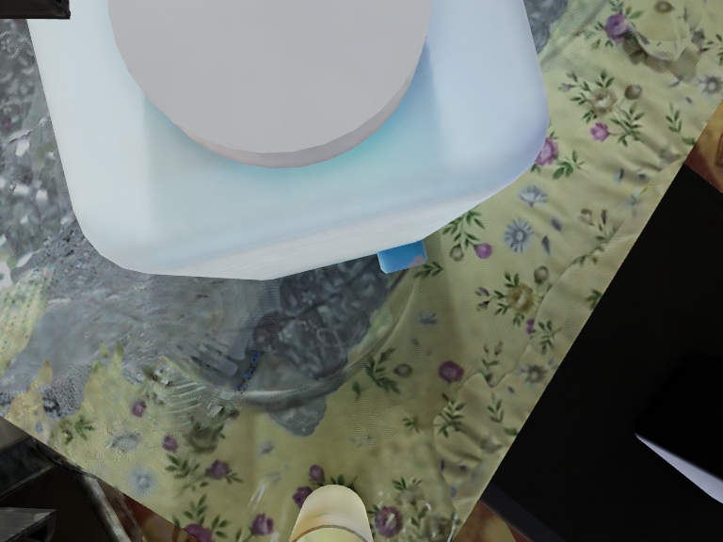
Estimate how far the spot at x=530, y=73 lies from the spot at x=557, y=405 in the physical scene. In cm, please. Digits only. 88.7
Estimate how far the spot at x=225, y=231 lies from the spot at x=382, y=82 in the physical scene. In cm, please. Digits only. 7.5
Estimate how far the spot at x=140, y=213 lies from the spot at x=571, y=352 in the physical scene. In cm, please. Digits only. 91.7
How much further from the lens than the spot at x=382, y=82 is the spot at x=495, y=480 (cm)? Digits only. 85.2
Which has more distance from the camera: the spot at x=225, y=231 or the spot at x=571, y=352? spot at x=571, y=352
Who is nearer to the camera, the spot at x=140, y=213 or the spot at x=557, y=405? spot at x=140, y=213
At what distance from the camera does the spot at x=530, y=73 appear (cm)? Digits only. 26.0
